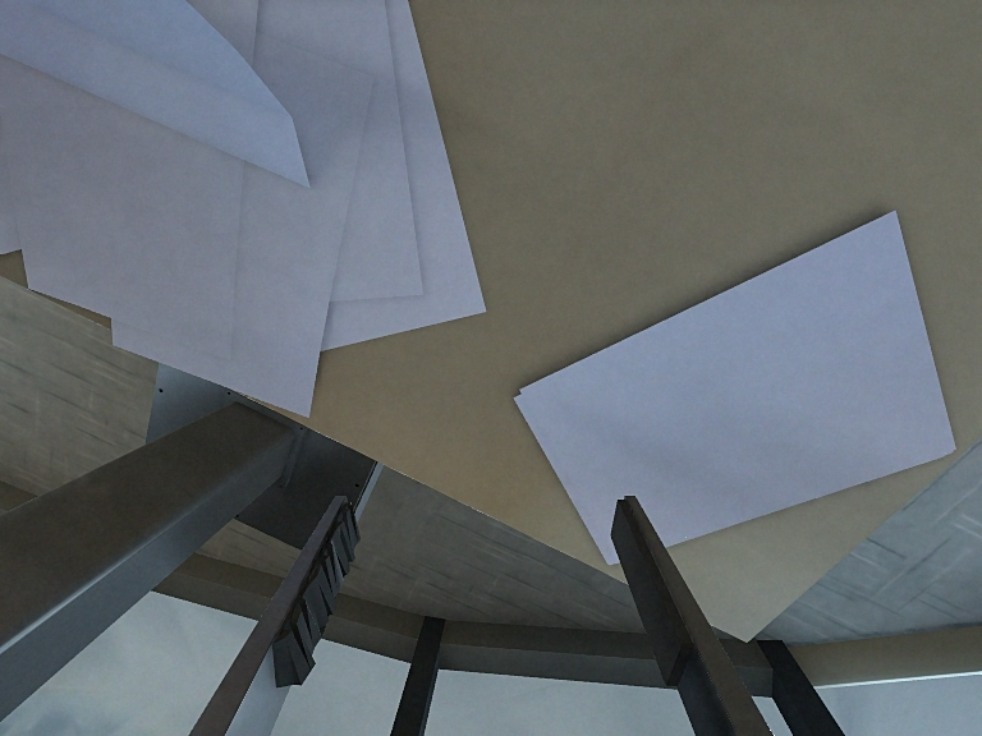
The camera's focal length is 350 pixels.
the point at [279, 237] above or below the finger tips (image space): above
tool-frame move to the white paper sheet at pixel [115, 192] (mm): left 315, up 119, forward 233
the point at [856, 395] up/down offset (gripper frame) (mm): down 32
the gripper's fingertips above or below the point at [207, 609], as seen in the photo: above
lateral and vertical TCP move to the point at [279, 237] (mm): left 176, up 85
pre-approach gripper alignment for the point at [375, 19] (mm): left 79, up 227
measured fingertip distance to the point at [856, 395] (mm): 338
